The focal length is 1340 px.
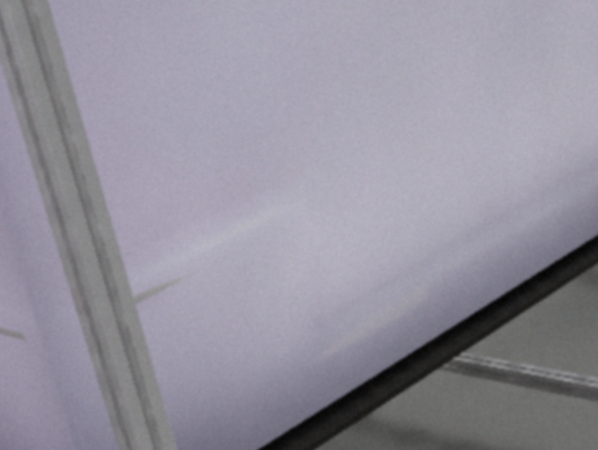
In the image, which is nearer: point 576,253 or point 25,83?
point 25,83

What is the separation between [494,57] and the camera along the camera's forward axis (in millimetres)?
1267

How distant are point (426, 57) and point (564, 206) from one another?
257 millimetres

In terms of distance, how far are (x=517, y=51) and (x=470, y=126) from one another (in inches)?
3.81

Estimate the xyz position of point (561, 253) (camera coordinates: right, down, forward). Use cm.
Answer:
(26.8, 2.9, 136.4)

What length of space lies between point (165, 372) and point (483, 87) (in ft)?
1.413

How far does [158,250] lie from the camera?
1.022 meters

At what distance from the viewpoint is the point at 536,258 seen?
4.387 ft

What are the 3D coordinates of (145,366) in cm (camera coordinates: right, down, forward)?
(-10.6, 9.8, 92.7)

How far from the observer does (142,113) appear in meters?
1.003

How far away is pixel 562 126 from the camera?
134.7 cm

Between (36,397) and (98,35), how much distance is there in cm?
27.4

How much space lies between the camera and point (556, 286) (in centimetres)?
134.3

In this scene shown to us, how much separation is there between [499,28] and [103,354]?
0.544 m

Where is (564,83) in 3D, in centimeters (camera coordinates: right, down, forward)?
(26.6, -14.1, 134.3)

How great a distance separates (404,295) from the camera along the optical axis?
1.211 m

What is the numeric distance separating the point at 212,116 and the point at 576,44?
1.539 ft

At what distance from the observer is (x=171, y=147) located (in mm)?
1024

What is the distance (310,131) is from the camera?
111.7 centimetres
